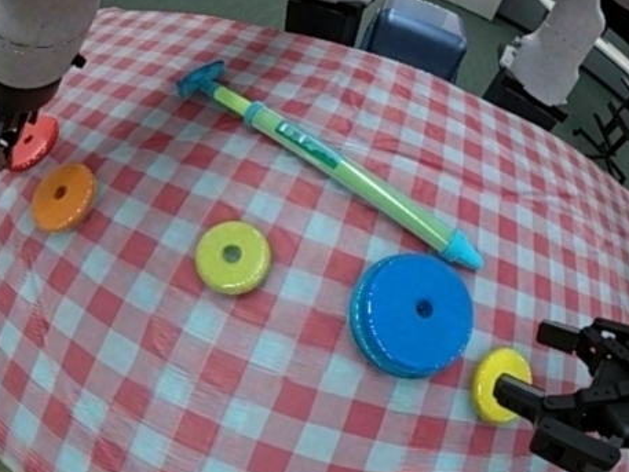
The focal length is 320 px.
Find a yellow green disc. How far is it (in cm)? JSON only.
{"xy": [244, 245], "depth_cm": 27.0}
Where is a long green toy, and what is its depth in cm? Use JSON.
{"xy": [267, 121], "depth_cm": 33.3}
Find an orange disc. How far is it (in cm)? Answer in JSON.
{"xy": [62, 211], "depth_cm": 25.7}
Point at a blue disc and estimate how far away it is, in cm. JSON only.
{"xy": [420, 274], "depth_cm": 26.4}
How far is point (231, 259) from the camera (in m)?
0.279
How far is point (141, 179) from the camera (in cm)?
30.6
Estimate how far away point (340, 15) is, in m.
0.567
